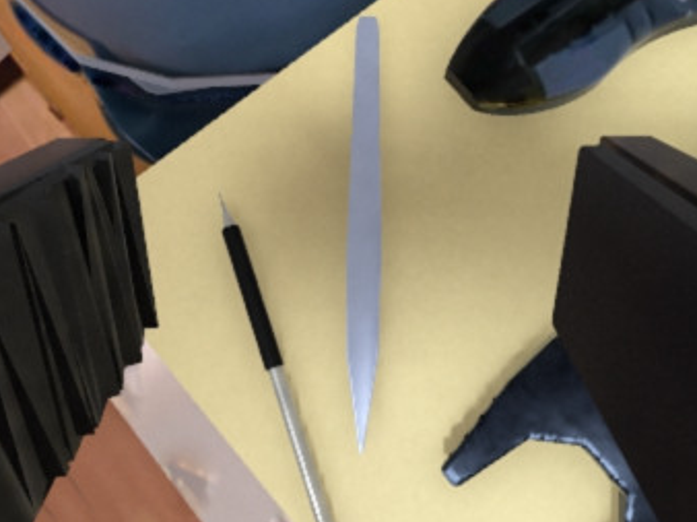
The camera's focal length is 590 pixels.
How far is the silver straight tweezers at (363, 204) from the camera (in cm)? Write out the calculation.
True size ≈ 15.1 cm
Edge pixels: (363, 17), (363, 445)
Size in the image = 445 − 17 = 428 px
Distance from the camera = focal length × true size ÷ size in the image = 590 × 15.1 ÷ 428 = 20.8 cm
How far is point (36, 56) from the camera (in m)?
0.541
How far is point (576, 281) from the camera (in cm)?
7.8
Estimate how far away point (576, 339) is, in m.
0.078
